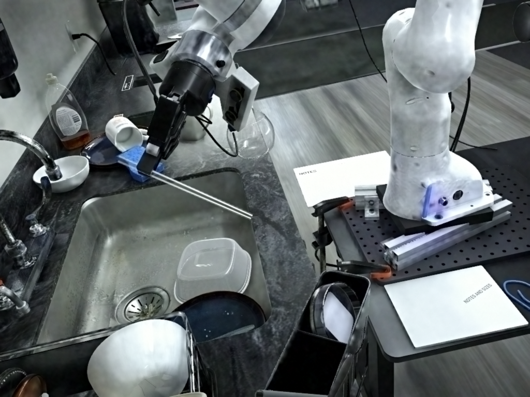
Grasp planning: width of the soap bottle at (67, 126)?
0.095 m
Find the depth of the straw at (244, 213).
0.625 m
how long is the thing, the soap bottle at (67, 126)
0.194 m
